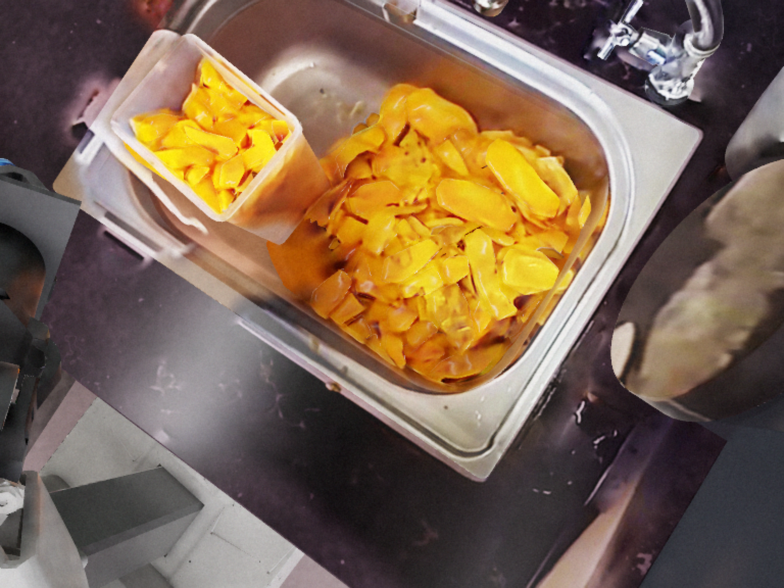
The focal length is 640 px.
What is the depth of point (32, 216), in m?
0.322
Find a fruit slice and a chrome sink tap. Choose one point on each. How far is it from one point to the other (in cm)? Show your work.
Fruit slice: pixel (518, 177), depth ≈ 67.6 cm
Chrome sink tap: pixel (679, 67), depth ≈ 51.1 cm
Offset across the image ≈ 11.3 cm
Depth offset = 67.6 − 51.1 = 16.5 cm
Total distance = √(offset across the image² + depth offset²) = √(11.3² + 16.5²) = 20.0 cm
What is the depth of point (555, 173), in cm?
67.9
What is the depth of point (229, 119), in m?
0.629
